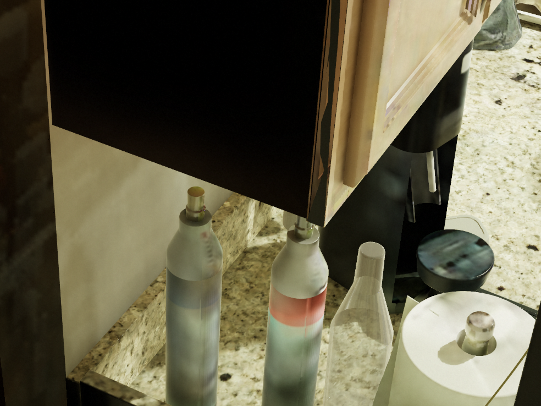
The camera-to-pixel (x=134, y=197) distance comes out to 1.53 metres.
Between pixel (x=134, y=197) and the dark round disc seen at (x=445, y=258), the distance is 0.46 metres.
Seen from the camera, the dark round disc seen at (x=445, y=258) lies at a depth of 1.74 metres.
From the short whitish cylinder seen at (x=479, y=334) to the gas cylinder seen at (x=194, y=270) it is 0.32 metres.
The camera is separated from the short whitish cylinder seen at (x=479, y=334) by 1.30 metres.
